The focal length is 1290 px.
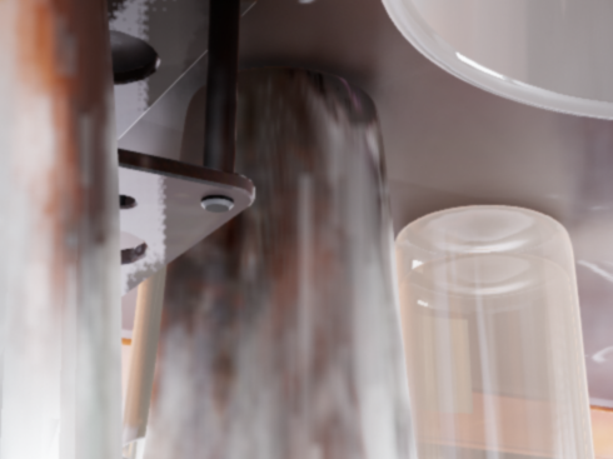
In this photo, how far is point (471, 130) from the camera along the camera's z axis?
1.408ft

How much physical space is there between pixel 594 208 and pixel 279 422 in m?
0.209

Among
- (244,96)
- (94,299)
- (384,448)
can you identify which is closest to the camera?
(94,299)

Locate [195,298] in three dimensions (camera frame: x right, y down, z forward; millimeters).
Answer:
(-31, 19, 359)

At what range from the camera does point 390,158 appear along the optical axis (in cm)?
45.4

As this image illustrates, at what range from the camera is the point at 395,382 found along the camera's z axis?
359 millimetres

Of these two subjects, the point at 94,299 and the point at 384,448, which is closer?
the point at 94,299

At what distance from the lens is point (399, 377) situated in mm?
363

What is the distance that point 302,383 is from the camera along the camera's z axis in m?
0.340

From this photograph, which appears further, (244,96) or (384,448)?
(244,96)

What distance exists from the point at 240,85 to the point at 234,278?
62 millimetres

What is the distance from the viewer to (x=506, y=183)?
1.557 feet

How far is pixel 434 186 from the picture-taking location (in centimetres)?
48.0

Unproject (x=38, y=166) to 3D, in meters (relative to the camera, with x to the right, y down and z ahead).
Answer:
(-0.041, -0.010, 0.196)

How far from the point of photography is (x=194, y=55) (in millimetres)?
365

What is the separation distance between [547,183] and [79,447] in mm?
312

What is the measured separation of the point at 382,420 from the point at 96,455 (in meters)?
0.163

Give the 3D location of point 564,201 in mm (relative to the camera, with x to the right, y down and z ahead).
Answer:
(98, -10, 492)

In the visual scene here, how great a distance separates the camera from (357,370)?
1.142 ft

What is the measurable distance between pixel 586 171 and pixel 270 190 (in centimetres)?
14.8

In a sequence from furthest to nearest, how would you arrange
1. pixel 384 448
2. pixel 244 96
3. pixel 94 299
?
pixel 244 96, pixel 384 448, pixel 94 299

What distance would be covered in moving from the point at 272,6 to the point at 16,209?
17.3 centimetres
